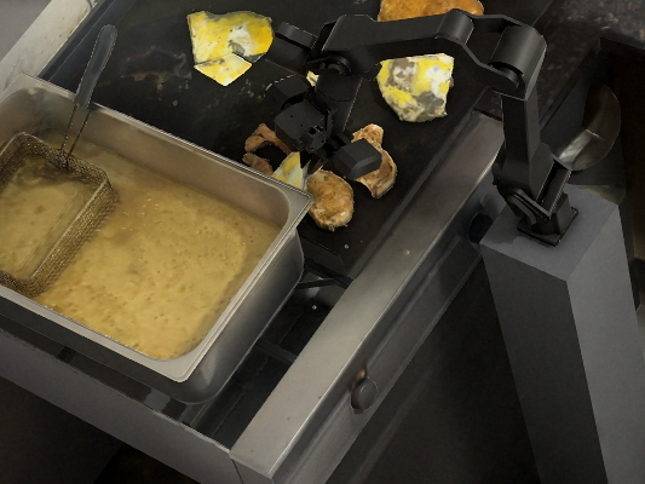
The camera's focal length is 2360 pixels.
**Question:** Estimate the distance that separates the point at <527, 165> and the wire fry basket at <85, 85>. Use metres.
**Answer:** 0.65 m.

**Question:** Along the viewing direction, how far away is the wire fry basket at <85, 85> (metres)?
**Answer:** 3.32 m.

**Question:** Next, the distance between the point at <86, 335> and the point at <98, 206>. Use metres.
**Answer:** 0.29 m.

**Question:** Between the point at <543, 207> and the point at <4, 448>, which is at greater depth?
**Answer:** The point at <4, 448>.

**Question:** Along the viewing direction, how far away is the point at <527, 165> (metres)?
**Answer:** 3.11 m.

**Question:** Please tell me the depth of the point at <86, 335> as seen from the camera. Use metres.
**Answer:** 3.11 m.

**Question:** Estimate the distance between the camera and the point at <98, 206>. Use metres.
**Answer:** 3.34 m.

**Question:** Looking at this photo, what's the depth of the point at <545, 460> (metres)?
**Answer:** 3.76 m.

